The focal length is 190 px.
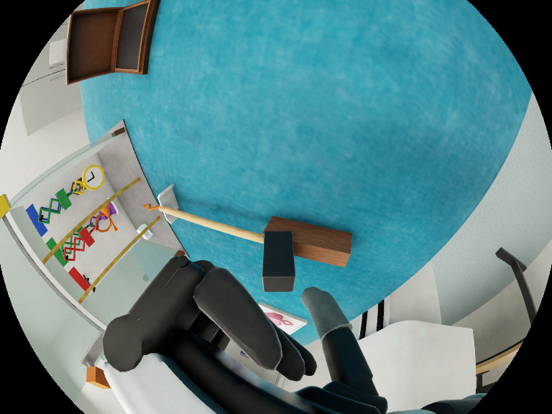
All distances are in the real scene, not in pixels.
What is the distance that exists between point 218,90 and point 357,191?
0.159 m

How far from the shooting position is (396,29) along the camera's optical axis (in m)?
0.077

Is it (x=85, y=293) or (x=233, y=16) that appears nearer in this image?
(x=233, y=16)

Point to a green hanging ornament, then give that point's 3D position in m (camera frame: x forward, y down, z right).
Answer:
[62,193], at (0.181, -0.022, -0.357)

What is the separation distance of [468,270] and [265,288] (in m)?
1.662

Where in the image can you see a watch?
(93, 176)

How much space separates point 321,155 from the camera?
15.9 centimetres

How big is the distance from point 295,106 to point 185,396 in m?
0.174

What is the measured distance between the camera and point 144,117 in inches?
7.83

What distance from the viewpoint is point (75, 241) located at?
20.5 centimetres

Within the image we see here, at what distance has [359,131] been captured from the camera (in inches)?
5.35

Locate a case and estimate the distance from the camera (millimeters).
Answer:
[126,47], 132 millimeters

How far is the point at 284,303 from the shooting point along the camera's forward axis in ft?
1.120

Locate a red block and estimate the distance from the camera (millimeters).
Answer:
(84, 233), 224 millimeters

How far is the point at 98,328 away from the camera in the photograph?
16.5 cm

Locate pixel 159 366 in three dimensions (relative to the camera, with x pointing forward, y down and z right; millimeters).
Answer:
(31, 40, -29)

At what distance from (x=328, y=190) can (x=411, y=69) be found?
5.12 inches

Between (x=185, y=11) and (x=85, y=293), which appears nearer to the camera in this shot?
(x=185, y=11)

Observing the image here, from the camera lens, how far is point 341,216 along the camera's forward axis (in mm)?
188

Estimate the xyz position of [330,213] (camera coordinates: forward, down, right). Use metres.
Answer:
(0.190, 0.007, 0.055)

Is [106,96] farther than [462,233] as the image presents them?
No
